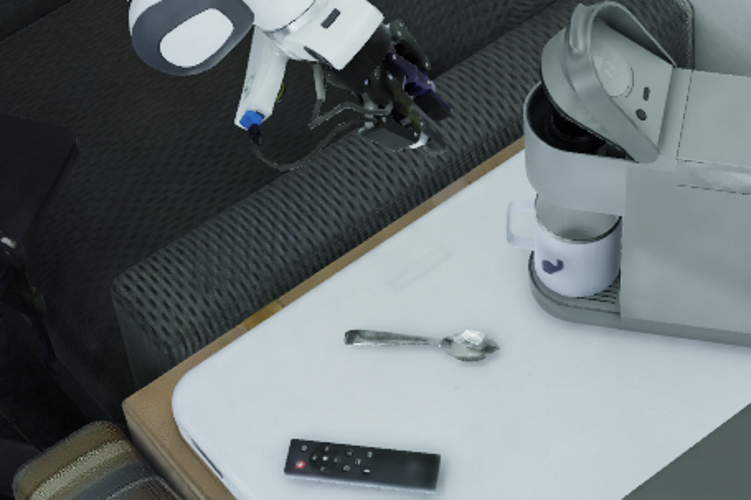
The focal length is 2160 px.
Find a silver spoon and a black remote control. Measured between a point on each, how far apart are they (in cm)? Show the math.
Silver spoon: at (469, 340), depth ≈ 220.0 cm
Black remote control: at (416, 477), depth ≈ 208.8 cm
Gap across the image ≈ 13.5 cm
Depth gap = 220.0 − 208.8 = 11.2 cm
Distance = √(gap across the image² + depth gap²) = √(13.5² + 11.2²) = 17.5 cm
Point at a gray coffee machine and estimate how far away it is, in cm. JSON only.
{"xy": [715, 185], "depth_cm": 198.1}
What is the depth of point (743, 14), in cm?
247.8
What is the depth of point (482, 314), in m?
2.223
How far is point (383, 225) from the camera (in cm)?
241.3
